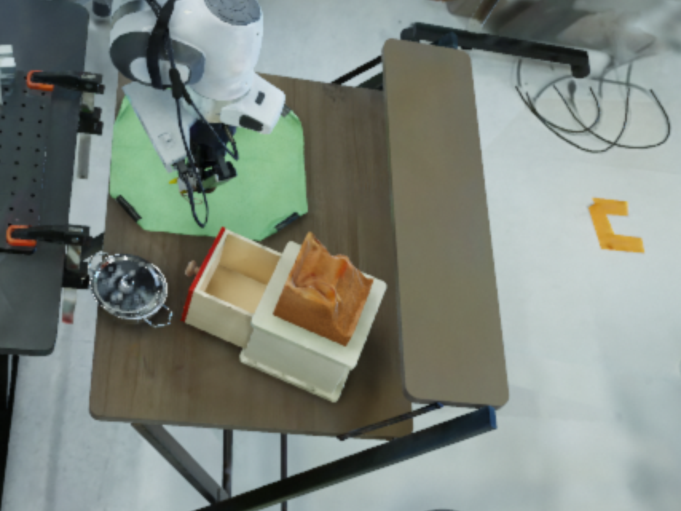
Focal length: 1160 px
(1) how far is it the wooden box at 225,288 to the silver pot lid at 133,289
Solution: 0.13 m
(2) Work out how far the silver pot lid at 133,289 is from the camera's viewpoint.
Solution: 1.60 m
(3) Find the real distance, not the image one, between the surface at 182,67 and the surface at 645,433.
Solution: 1.60 m
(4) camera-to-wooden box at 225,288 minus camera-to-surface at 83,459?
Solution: -0.57 m
